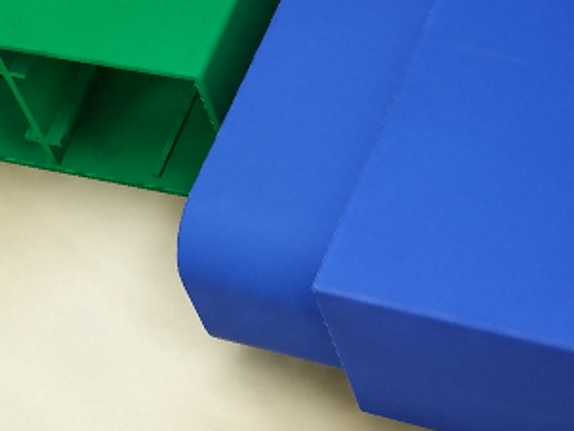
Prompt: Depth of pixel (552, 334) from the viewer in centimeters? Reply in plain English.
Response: Its depth is about 22 cm.

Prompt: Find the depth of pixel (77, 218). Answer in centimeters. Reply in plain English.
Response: Approximately 29 cm.

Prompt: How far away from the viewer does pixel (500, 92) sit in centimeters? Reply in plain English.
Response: About 24 cm from the camera.

